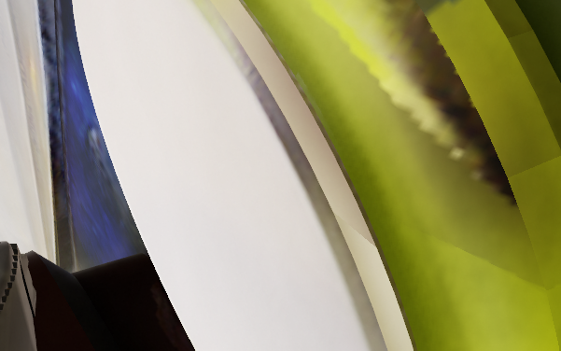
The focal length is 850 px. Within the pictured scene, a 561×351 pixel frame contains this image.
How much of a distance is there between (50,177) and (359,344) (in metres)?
0.352

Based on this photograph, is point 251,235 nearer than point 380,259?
No

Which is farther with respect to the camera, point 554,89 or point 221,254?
point 221,254

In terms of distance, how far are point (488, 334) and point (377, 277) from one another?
0.015 meters

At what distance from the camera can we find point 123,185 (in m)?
0.194

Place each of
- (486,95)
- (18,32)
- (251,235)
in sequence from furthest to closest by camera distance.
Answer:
(18,32), (251,235), (486,95)

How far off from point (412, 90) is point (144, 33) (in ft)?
0.164

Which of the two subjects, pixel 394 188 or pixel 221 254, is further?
pixel 221 254

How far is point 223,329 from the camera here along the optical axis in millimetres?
161

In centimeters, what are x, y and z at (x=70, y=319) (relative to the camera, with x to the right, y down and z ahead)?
(-7.4, 5.1, 29.9)

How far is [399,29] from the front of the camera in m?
0.093

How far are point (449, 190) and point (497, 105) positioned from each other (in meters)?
0.011

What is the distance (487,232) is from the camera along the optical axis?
0.093 m

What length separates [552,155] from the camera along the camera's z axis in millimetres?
91

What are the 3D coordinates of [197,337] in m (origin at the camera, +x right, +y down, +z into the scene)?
(-0.018, 0.036, 0.187)

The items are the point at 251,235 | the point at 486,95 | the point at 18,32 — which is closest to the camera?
the point at 486,95

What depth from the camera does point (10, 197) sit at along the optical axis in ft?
1.726

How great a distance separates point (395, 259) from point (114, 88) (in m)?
0.078

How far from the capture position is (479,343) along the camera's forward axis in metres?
0.100

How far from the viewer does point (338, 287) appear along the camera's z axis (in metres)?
0.098

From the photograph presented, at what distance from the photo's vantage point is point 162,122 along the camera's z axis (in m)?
0.139

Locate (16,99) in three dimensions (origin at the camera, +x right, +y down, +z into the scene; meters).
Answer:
(-0.125, -0.036, 0.395)

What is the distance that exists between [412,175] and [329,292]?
0.017 metres
